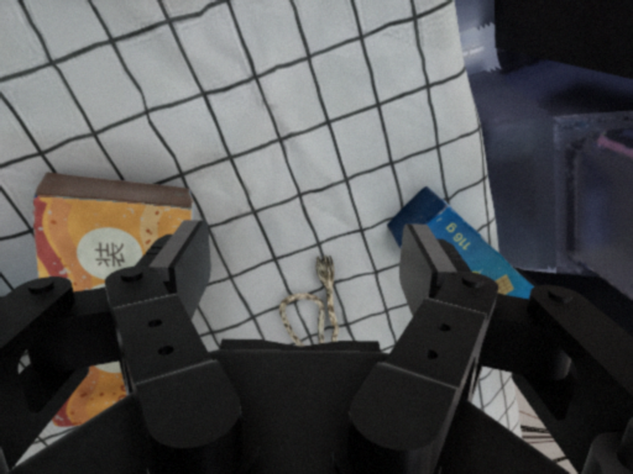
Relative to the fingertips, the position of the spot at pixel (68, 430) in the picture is lower.
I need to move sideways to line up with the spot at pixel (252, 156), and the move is 4cm left.
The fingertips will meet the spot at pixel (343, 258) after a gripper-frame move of 3cm right, 11cm down and 22cm forward.
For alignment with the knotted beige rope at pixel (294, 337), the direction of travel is left.
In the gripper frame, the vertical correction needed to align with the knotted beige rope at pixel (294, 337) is 19cm down.
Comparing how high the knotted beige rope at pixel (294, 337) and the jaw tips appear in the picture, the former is lower.
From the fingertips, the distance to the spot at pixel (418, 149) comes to 23cm.
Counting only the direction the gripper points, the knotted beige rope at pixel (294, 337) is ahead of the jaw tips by 21cm.
